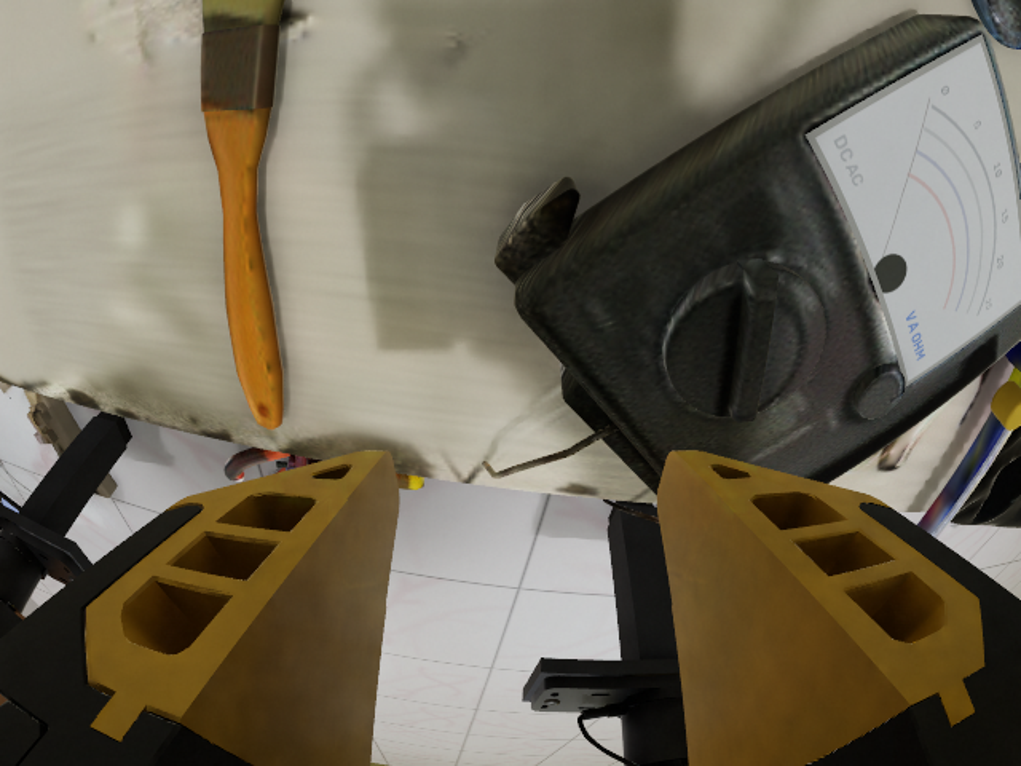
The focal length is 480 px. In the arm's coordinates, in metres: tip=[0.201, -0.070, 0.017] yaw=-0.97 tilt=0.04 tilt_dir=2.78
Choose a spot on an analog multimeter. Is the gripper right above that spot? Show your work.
Analog multimeter: at (788, 230)
Going straight down, the gripper lands at: (529, 293)
Error right in the picture ≈ 0.061 m
Error up in the picture ≈ 0.036 m
Picture right, in the arm's axes = (cos(yaw), sin(yaw)) = (cos(-0.97), sin(-0.97)) = (0.565, -0.825)
Picture up, in the arm's axes = (-sin(yaw), cos(yaw)) = (0.825, 0.565)
Move = error right × picture right + error up × picture up = 0.061 × (0.565, -0.825) + 0.036 × (0.825, 0.565) = (0.064, -0.030) m
Goal = tip + move = (0.201, -0.070) + (0.064, -0.030) = (0.265, -0.100) m
Length of the move = √(0.064² + (-0.030)²) = 0.071 m
Lined up (within 0.02 m)? 0.071 ≥ 0.02, so no
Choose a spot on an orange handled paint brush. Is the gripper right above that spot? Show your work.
Orange handled paint brush: at (248, 71)
Going straight down, the gripper lands at: (529, 293)
Error right in the picture ≈ -0.076 m
Error up in the picture ≈ 0.075 m
Picture right, in the arm's axes = (cos(yaw), sin(yaw)) = (cos(-0.97), sin(-0.97)) = (0.565, -0.825)
Picture up, in the arm's axes = (-sin(yaw), cos(yaw)) = (0.825, 0.565)
Move = error right × picture right + error up × picture up = -0.076 × (0.565, -0.825) + 0.075 × (0.825, 0.565) = (0.019, 0.105) m
Goal = tip + move = (0.201, -0.070) + (0.019, 0.105) = (0.220, 0.035) m
Length of the move = √(0.019² + 0.105²) = 0.107 m
Lined up (within 0.02 m)? 0.107 ≥ 0.02, so no
